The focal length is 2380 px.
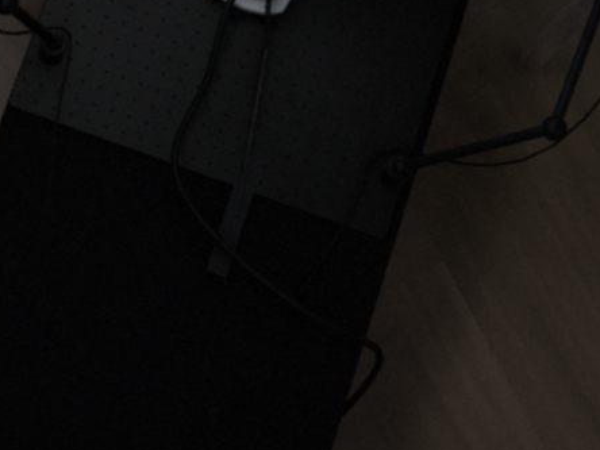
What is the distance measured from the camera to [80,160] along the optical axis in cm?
387.0

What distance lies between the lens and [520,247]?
4799mm

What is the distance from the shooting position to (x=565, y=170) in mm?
4857

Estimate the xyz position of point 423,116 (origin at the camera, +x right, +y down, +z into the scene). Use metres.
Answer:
(0.209, -0.182, 4.008)

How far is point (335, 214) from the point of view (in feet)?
12.873

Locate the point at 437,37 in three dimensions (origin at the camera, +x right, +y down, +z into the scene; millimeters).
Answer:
(234, -320, 4036)

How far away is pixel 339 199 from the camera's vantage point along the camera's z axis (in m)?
3.931

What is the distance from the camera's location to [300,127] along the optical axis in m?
3.948

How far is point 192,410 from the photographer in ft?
12.494

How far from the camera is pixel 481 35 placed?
4892 mm

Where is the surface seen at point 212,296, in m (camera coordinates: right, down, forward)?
(-0.141, 0.116, 3.860)

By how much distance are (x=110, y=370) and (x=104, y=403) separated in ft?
0.173

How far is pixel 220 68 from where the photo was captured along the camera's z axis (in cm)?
394.5
